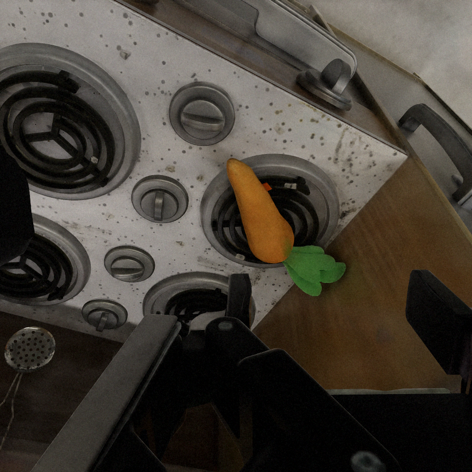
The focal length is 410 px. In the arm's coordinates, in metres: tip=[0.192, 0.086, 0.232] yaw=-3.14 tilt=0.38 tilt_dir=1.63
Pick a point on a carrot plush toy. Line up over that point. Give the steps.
Carrot plush toy: pixel (274, 242)
Where the gripper would land: (277, 91)
Offset right in the image ≈ -0.004 m
Offset up in the image ≈ -0.109 m
Image right, in the arm's axes = (cos(yaw), sin(yaw)) = (cos(-3.14), sin(-3.14)) = (-1.000, -0.002)
Image up, in the arm's axes = (-sin(yaw), cos(yaw)) = (0.002, -1.000)
Move = offset right · image right + offset up · image up = -0.004 · (-1.000, -0.002) + (-0.109) · (0.002, -1.000) = (0.004, 0.109) m
Goal = tip + move = (0.192, 0.086) + (0.004, 0.109) = (0.196, 0.195) m
Length of the move = √(0.004² + 0.109²) = 0.109 m
Lined up before the move (within 0.02 m)? 0.109 ≥ 0.02, so no
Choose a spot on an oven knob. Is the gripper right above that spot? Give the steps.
Oven knob: pixel (332, 83)
Where the gripper would land: (277, 91)
Offset right in the image ≈ 0.052 m
Offset up in the image ≈ -0.009 m
Image right, in the arm's axes = (cos(yaw), sin(yaw)) = (cos(-3.14), sin(-3.14)) = (-1.000, -0.002)
Image up, in the arm's axes = (-sin(yaw), cos(yaw)) = (0.002, -1.000)
Move = offset right · image right + offset up · image up = 0.052 · (-1.000, -0.002) + (-0.009) · (0.002, -1.000) = (-0.052, 0.009) m
Goal = tip + move = (0.192, 0.086) + (-0.052, 0.009) = (0.140, 0.095) m
Length of the move = √((-0.052)² + 0.009²) = 0.053 m
Lined up (within 0.02 m)? 0.053 ≥ 0.02, so no
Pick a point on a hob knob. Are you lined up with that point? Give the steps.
Hob knob: pixel (193, 117)
Where the gripper would land: (277, 91)
Offset right in the image ≈ -0.066 m
Offset up in the image ≈ -0.011 m
Image right, in the arm's axes = (cos(yaw), sin(yaw)) = (cos(-3.14), sin(-3.14)) = (-1.000, -0.002)
Image up, in the arm's axes = (-sin(yaw), cos(yaw)) = (0.002, -1.000)
Move = offset right · image right + offset up · image up = -0.066 · (-1.000, -0.002) + (-0.011) · (0.002, -1.000) = (0.066, 0.011) m
Goal = tip + move = (0.192, 0.086) + (0.066, 0.011) = (0.258, 0.097) m
Length of the move = √(0.066² + 0.011²) = 0.067 m
Lined up (within 0.02 m)? 0.067 ≥ 0.02, so no
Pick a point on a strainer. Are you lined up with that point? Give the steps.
Strainer: pixel (11, 364)
Where the gripper would land: (277, 91)
Offset right in the image ≈ -0.263 m
Offset up in the image ≈ -0.227 m
Image right, in the arm's axes = (cos(yaw), sin(yaw)) = (cos(-3.14), sin(-3.14)) = (-1.000, -0.002)
Image up, in the arm's axes = (-sin(yaw), cos(yaw)) = (0.002, -1.000)
Move = offset right · image right + offset up · image up = -0.263 · (-1.000, -0.002) + (-0.227) · (0.002, -1.000) = (0.263, 0.228) m
Goal = tip + move = (0.192, 0.086) + (0.263, 0.228) = (0.455, 0.314) m
Length of the move = √(0.263² + 0.228²) = 0.348 m
Lined up (within 0.02 m)? 0.348 ≥ 0.02, so no
